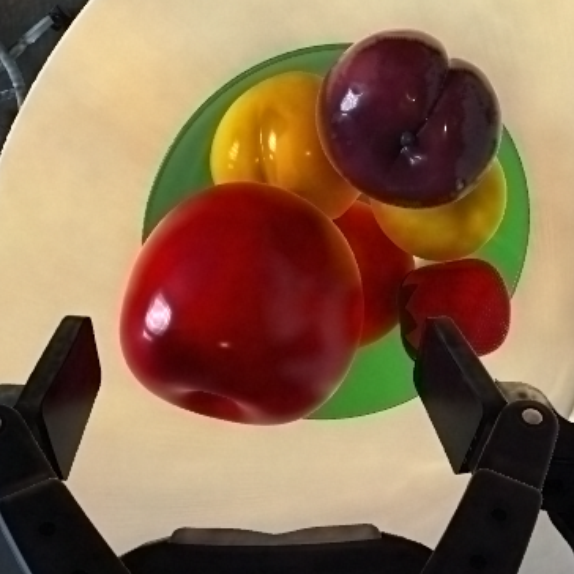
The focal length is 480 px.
Quick one: the dark purple plum toy seen at 395,114 nearer the lens than the spot at pixel 559,462? (yes/no) no
Find the depth of the large red fruit toy seen at 262,268. Give it in inches. 4.9
Distance from camera to the spot at pixel 221,7: does it exceed 4 inches? (yes/no) yes
Depth comparison between the spot at pixel 358,469 and the spot at pixel 126,120: which is farther? spot at pixel 358,469
Find the distance between the spot at pixel 259,208 and the camera. Give it in inches. 5.3
